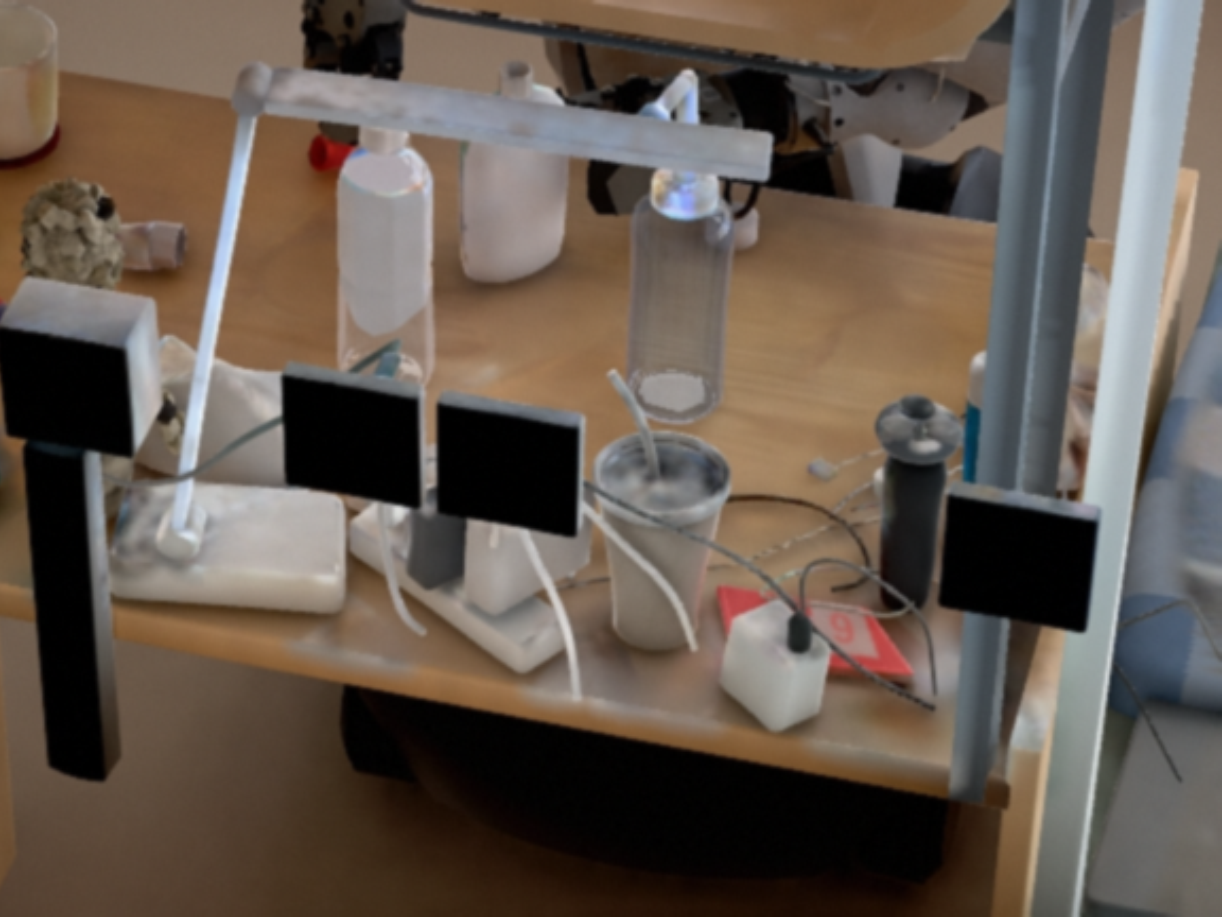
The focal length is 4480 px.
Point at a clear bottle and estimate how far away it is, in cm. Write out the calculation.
Pixel: (671, 359)
Endpoints: (628, 306), (727, 312)
Size in pixels = √((727 - 628)² + (312 - 306)²) = 99 px
True size ≈ 6.5 cm
Distance = focal length · true size / size in pixels = 4480 · 6.5 / 99 = 294.1 cm
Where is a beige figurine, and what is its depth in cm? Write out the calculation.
Pixel: (85, 226)
Endpoints: (21, 223), (116, 238)
Size in pixels = √((116 - 21)² + (238 - 223)²) = 96 px
True size ≈ 6.0 cm
Distance = focal length · true size / size in pixels = 4480 · 6.0 / 96 = 280.0 cm
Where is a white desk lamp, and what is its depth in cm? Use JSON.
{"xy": [662, 136], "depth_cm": 255.5}
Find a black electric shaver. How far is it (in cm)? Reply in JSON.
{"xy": [909, 555], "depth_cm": 275.6}
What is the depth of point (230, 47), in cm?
469.1
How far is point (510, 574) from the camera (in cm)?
273.4
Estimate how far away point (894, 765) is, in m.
2.685
